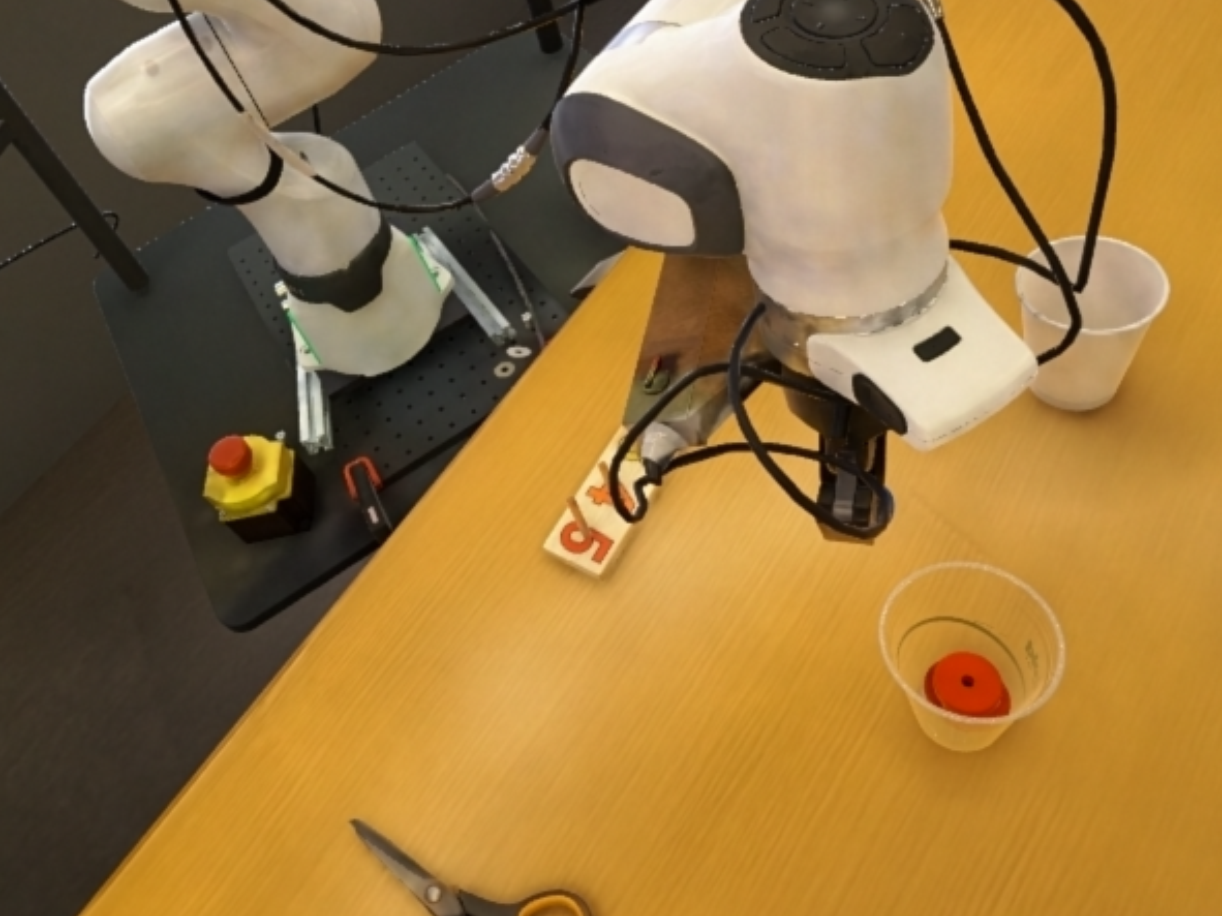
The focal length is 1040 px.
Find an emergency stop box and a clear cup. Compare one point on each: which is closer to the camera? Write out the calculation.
Emergency stop box: at (282, 484), depth ≈ 98.5 cm
Clear cup: at (1022, 635), depth ≈ 60.9 cm
Compare the depths: 60.9 < 98.5
Closer to the camera: clear cup
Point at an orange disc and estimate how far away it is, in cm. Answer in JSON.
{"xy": [954, 699], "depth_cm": 61.8}
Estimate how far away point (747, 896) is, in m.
0.628
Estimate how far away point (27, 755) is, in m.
2.007
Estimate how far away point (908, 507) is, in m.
0.756
